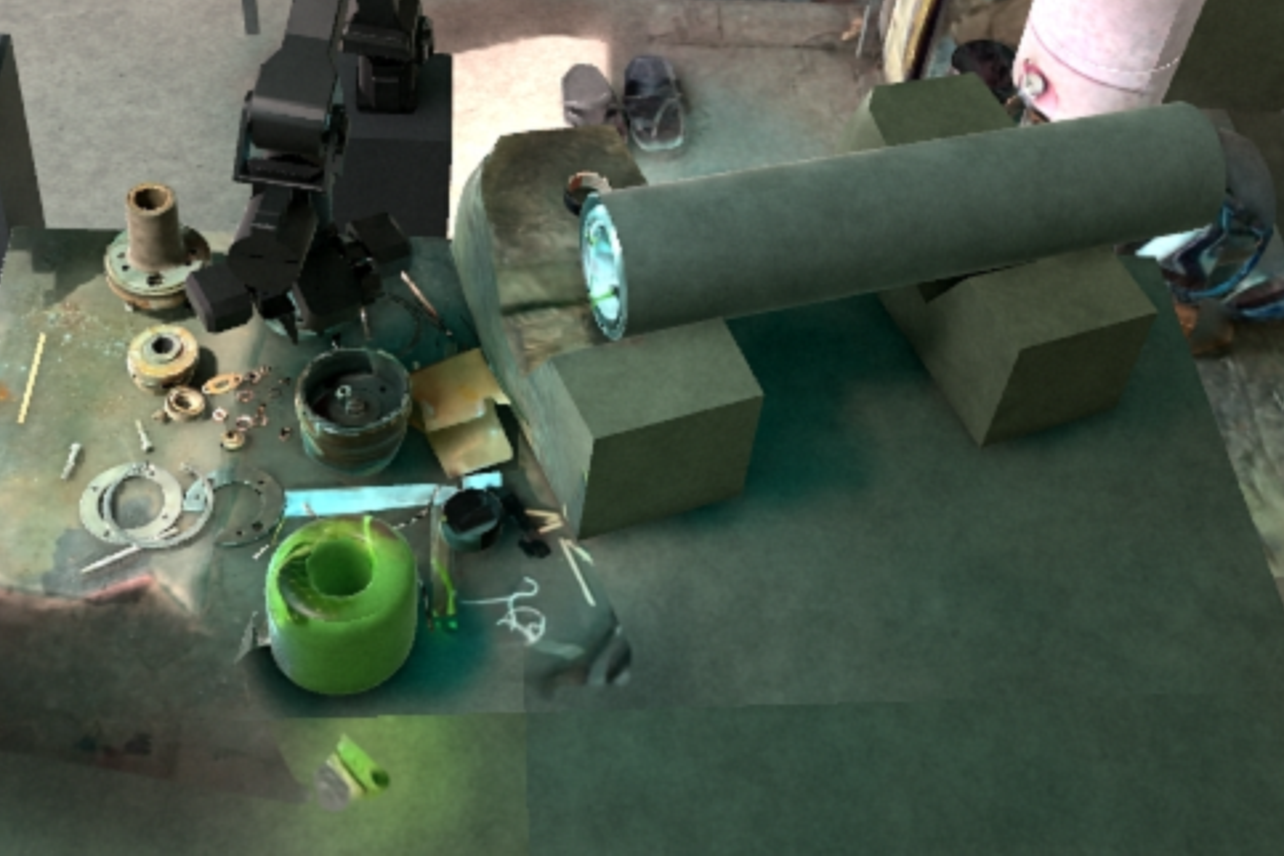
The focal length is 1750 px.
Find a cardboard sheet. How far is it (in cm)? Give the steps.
Position in the image: (447, 389)
Edges: (441, 360), (477, 470)
Size in pixels = √((477 - 441)² + (470 - 360)²) = 116 px
Physical size ≈ 10.9 cm
Depth = focal length · physical size / size in pixels = 1750 · 10.9 / 116 = 164.4 cm
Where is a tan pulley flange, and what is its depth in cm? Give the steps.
Position in the image: (152, 373)
Edges: (128, 360), (196, 360)
Size in pixels = 196 - 128 = 68 px
Physical size ≈ 5.8 cm
Depth = focal length · physical size / size in pixels = 1750 · 5.8 / 68 = 149.3 cm
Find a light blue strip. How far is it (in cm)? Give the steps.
Position in the image: (421, 495)
Edges: (287, 503), (433, 495)
Size in pixels = √((433 - 287)² + (503 - 495)²) = 146 px
Physical size ≈ 12.2 cm
Depth = focal length · physical size / size in pixels = 1750 · 12.2 / 146 = 146.2 cm
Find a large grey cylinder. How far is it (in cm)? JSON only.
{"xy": [673, 283], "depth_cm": 149.8}
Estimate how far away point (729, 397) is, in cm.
148.3
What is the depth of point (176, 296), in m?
1.593
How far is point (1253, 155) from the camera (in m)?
2.945
